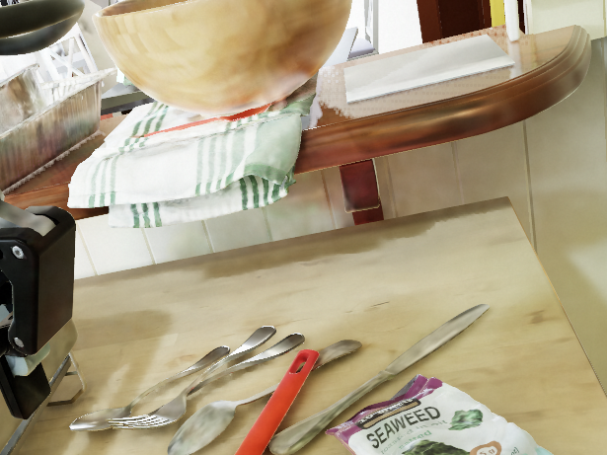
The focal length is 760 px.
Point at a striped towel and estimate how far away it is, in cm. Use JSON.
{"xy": [147, 181], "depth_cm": 75.9}
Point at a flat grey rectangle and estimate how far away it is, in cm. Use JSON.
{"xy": [396, 68], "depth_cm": 84.5}
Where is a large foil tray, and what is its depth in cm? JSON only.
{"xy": [46, 128], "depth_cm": 85.7}
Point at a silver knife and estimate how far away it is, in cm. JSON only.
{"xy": [444, 333], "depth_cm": 64.8}
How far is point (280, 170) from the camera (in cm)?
71.3
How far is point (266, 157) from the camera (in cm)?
70.8
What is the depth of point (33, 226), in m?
0.281
